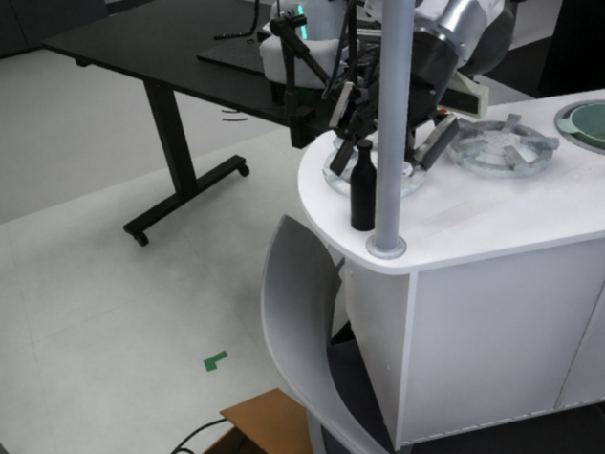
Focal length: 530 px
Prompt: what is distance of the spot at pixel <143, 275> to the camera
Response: roughly 1.92 metres

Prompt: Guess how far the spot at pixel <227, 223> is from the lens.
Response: roughly 2.12 metres

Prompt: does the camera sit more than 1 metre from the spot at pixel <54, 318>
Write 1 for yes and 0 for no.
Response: 1

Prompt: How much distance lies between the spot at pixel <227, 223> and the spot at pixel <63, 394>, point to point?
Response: roughly 0.85 metres

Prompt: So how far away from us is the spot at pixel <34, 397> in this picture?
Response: roughly 1.55 metres

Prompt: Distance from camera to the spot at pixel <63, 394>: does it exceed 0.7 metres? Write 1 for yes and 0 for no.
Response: 1

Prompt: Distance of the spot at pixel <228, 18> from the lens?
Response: roughly 1.70 metres

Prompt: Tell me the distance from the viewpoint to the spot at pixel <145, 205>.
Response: roughly 2.26 metres

